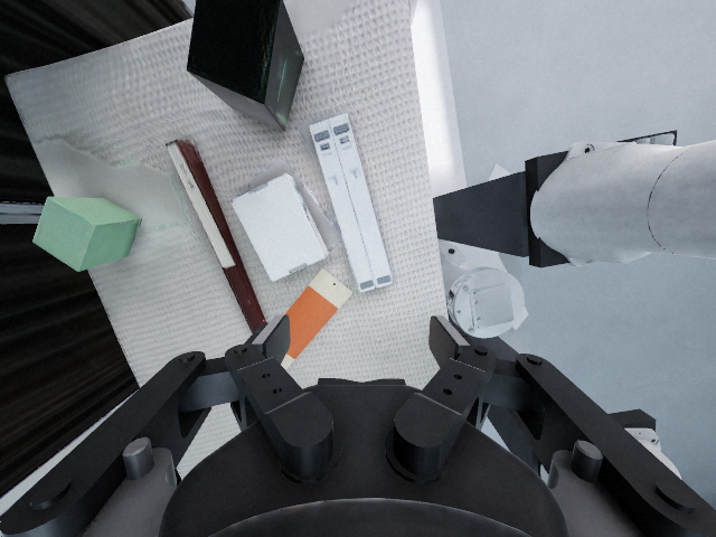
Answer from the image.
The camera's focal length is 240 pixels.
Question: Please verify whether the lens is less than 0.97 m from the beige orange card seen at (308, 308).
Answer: Yes

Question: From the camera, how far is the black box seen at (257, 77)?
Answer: 0.260 m

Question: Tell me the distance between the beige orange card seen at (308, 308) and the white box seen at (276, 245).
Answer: 0.124 m

